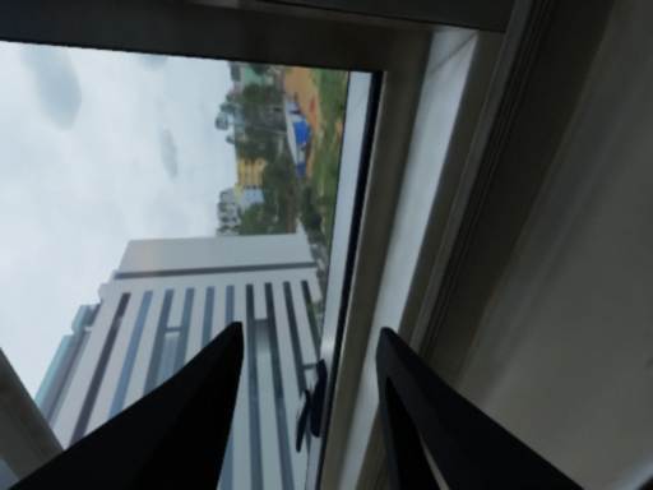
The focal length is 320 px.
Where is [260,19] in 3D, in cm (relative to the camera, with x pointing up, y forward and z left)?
(15.6, 22.4, 4.5)

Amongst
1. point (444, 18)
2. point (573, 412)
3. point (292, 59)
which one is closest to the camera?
point (444, 18)

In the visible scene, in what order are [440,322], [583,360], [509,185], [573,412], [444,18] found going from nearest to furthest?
1. [444,18]
2. [509,185]
3. [440,322]
4. [583,360]
5. [573,412]

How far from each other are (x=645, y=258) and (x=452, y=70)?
39.0cm

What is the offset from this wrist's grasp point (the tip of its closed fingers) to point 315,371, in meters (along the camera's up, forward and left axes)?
(-0.168, 0.401, 0.012)

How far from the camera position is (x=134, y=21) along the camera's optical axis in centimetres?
21.0

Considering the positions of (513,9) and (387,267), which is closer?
(513,9)

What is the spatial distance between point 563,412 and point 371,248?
56.2cm

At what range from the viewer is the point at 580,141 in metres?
0.30

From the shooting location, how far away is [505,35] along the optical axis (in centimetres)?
21.0

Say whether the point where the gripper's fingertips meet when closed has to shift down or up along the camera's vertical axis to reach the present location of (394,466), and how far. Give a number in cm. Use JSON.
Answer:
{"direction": "down", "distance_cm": 2.7}

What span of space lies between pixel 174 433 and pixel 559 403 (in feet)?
2.40

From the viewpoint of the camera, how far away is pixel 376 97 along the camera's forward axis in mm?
277

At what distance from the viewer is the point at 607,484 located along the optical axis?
94.0cm

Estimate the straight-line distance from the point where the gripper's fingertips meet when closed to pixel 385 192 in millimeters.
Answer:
234

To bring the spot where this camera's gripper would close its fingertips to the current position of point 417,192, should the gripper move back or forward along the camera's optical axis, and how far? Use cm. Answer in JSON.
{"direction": "forward", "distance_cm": 18.1}

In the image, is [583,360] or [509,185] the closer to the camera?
[509,185]

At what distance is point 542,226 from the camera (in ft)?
1.12

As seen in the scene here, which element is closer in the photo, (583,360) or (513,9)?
(513,9)

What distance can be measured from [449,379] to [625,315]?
0.30 m

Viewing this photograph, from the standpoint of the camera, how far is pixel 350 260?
14.37 inches

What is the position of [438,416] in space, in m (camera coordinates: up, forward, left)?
(-0.033, 0.062, -0.021)

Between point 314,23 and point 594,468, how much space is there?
117.9 centimetres

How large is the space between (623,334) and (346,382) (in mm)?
437

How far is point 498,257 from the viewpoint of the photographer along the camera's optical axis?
31.5 centimetres

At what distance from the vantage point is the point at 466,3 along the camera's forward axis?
196mm

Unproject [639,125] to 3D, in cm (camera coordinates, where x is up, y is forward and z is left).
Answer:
(11.1, 30.2, -29.2)
